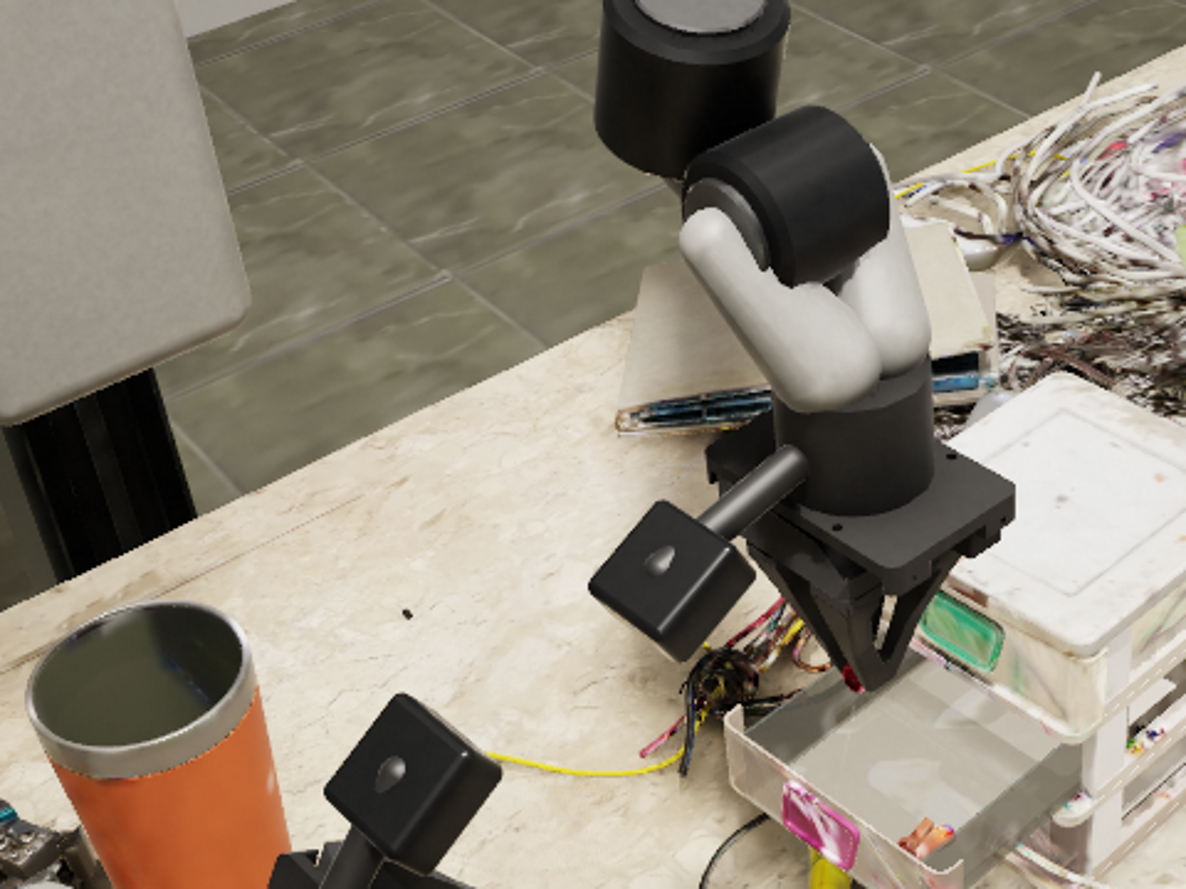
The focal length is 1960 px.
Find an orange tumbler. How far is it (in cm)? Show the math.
Location: (171, 811)
Endpoints: (57, 774), (269, 731)
Apparent span = sqrt((269 - 57)^2 + (774 - 731)^2) = 216 px
True span: about 8.3 cm
Depth = focal length * true span / apparent span = 1960 * 8.3 / 216 = 75.3 cm
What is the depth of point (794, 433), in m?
0.679
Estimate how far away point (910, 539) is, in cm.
67.5
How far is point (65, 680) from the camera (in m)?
0.800
